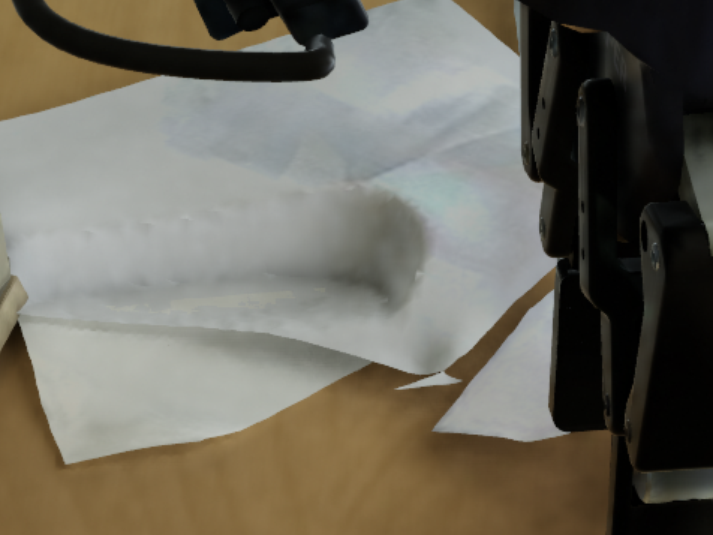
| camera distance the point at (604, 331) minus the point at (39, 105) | -51 cm |
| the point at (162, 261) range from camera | 151 cm |
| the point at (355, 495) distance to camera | 144 cm |
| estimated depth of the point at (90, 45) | 93 cm |
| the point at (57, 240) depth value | 151 cm |
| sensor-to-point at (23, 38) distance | 162 cm |
